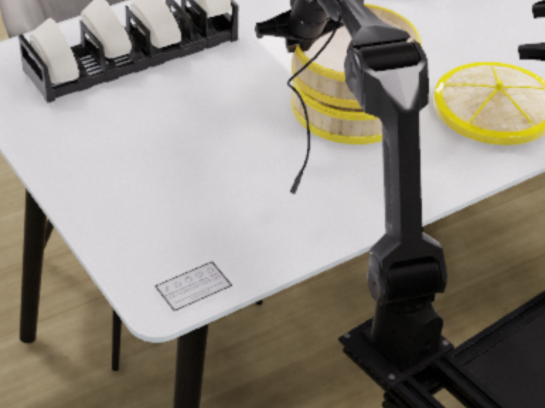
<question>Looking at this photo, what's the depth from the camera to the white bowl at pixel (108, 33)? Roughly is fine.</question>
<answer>Approx. 2.0 m.</answer>
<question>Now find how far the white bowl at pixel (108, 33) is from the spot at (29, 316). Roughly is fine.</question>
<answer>Approx. 0.8 m.</answer>
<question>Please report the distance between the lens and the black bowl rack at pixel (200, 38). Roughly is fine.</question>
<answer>Approx. 2.2 m.</answer>
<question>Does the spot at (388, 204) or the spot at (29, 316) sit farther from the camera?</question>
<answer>The spot at (29, 316).</answer>
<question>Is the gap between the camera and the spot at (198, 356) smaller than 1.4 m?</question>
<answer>No.</answer>
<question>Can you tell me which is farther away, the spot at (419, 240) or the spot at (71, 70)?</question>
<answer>The spot at (71, 70).</answer>
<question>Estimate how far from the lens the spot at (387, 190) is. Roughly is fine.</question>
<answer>Approx. 1.6 m.</answer>
